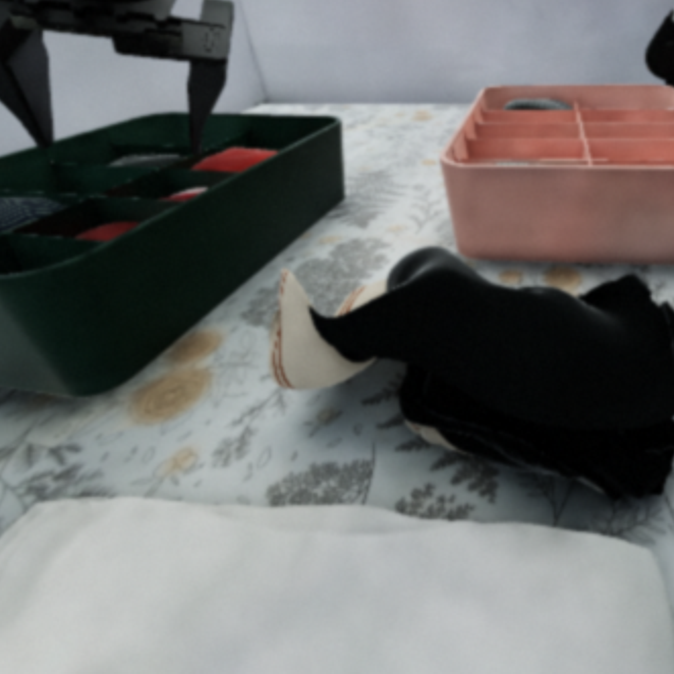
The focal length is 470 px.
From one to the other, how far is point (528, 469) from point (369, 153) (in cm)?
51.6

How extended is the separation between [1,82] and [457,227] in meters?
0.296

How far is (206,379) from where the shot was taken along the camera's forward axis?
1.081ft

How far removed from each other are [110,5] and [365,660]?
358 millimetres

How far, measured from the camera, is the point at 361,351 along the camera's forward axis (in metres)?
0.226

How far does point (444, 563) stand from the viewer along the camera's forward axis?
193 mm

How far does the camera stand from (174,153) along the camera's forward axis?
513 millimetres

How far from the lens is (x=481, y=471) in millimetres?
232

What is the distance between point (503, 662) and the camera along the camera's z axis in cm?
16.5

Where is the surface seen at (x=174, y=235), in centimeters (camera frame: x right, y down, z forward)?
(-9.0, -7.1, 32.6)

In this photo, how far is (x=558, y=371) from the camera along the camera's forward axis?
0.604 feet

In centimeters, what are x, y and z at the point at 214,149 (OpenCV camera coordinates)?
(-11.0, -19.1, 48.6)

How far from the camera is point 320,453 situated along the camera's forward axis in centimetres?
26.6

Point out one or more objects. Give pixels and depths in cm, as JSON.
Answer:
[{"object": "pink divided box", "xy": [666, 182], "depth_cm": 25.4}, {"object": "green divided box", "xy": [135, 284], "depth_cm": 31.6}]
